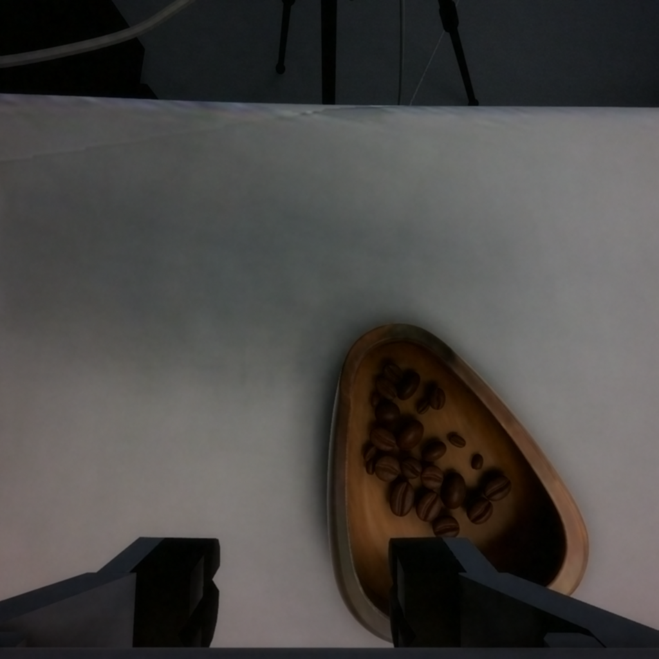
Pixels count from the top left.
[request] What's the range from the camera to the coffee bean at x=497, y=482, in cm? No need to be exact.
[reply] ~13 centimetres
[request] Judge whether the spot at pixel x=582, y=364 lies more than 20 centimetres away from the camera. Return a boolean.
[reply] false
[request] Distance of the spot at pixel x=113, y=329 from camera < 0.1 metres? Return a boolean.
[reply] false
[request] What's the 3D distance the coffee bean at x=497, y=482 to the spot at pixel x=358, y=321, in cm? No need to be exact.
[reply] ~7 centimetres
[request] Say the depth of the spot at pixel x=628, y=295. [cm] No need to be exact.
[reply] ~15 centimetres
